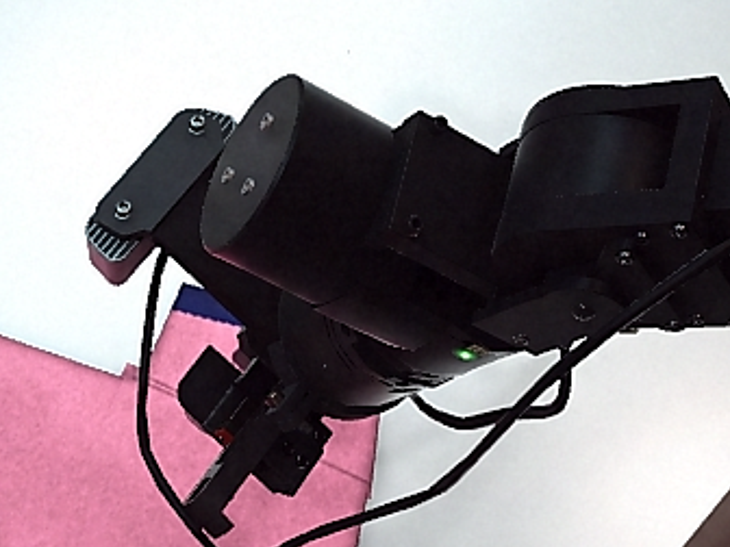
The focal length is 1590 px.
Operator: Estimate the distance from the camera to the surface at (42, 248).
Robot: 30.1 inches.
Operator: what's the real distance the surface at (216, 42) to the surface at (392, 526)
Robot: 10.6 inches.
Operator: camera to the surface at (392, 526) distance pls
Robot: 28.5 inches.
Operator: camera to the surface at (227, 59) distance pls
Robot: 32.2 inches.
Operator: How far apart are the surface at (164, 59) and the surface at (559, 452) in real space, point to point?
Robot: 11.1 inches.
